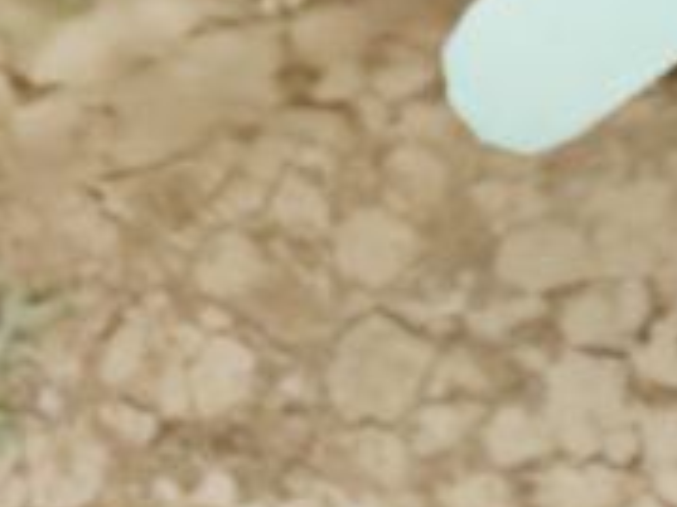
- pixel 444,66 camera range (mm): 834
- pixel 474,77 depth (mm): 806
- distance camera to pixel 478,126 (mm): 827
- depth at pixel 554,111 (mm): 792
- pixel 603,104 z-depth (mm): 784
